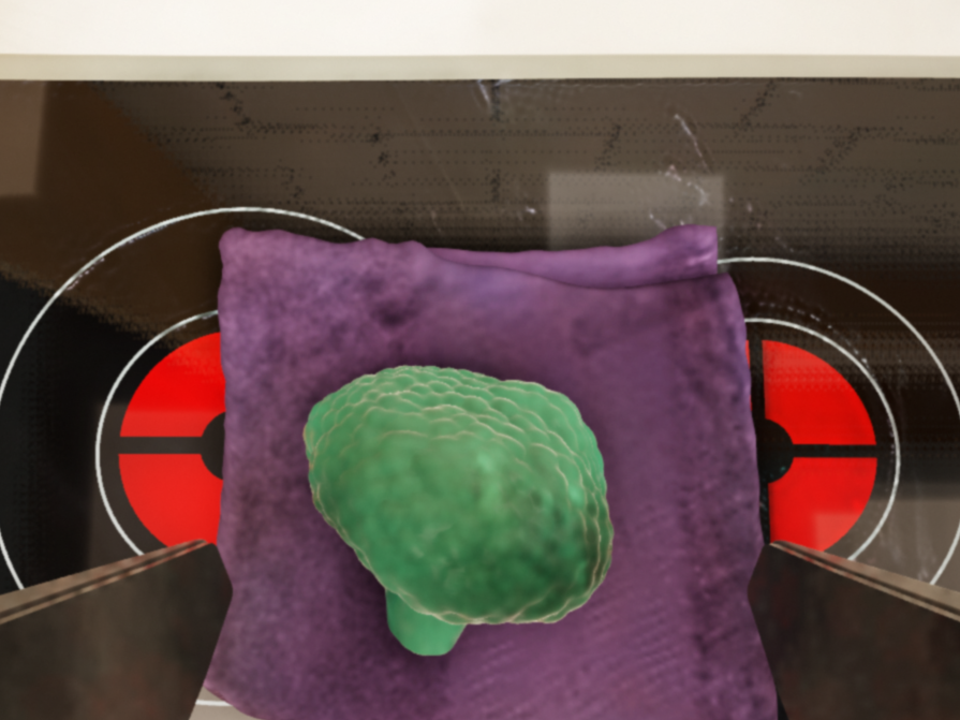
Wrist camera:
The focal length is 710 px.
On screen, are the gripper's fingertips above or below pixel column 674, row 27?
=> below
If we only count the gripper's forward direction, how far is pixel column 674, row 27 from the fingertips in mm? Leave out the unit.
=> 127
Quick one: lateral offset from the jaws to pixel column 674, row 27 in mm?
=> 44 right
